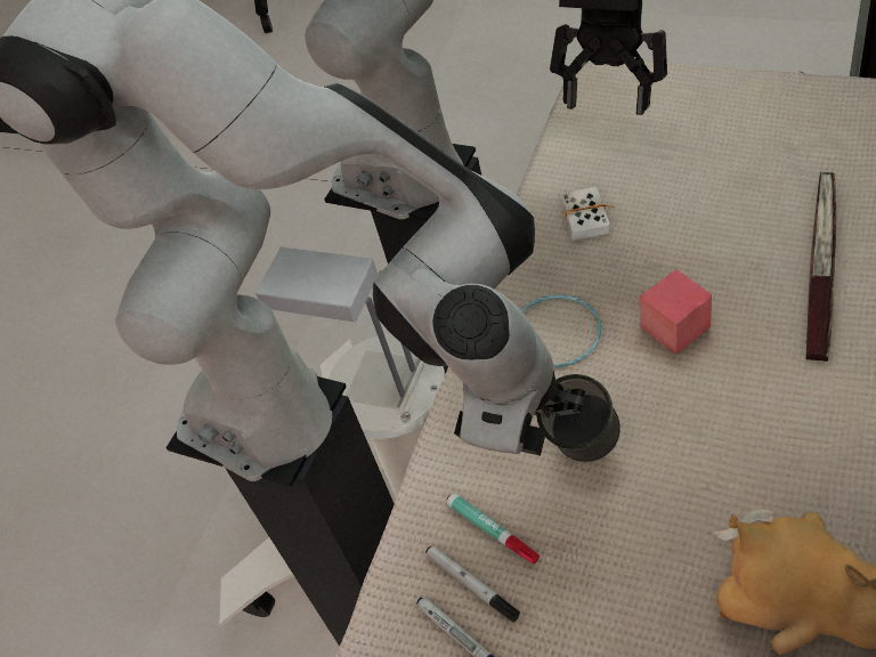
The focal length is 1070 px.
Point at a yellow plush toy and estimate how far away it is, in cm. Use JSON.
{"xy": [787, 578], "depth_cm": 112.1}
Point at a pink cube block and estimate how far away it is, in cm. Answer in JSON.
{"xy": [686, 311], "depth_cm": 140.4}
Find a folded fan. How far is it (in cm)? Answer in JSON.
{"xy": [816, 288], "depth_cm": 145.9}
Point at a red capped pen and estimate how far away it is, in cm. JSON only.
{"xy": [492, 529], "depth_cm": 131.1}
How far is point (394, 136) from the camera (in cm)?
98.4
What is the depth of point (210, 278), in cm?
117.7
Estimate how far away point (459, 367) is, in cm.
97.6
